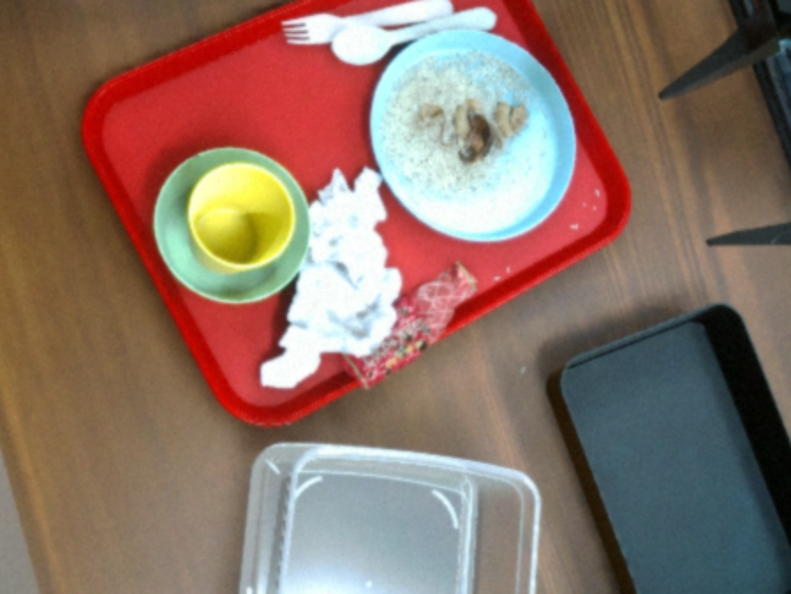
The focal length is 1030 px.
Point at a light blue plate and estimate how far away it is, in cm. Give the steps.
Location: (559, 168)
Edges: (395, 58), (550, 213)
Span in pixels = sqrt((550 - 395)^2 + (213 - 58)^2) = 219 px
Physical span: about 18.6 cm
Distance = focal length * physical span / span in pixels = 1030 * 18.6 / 219 = 87.5 cm
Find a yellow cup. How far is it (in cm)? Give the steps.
Location: (251, 210)
Edges: (241, 163), (241, 271)
Span in pixels = 271 - 163 = 108 px
Physical span: about 8.0 cm
Distance = focal length * physical span / span in pixels = 1030 * 8.0 / 108 = 76.3 cm
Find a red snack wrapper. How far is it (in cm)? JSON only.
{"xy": [428, 325], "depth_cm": 83.1}
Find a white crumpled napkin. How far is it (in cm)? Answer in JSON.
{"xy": [347, 244], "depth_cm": 81.0}
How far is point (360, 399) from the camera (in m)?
0.829
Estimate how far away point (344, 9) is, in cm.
88.1
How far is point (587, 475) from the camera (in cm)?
83.4
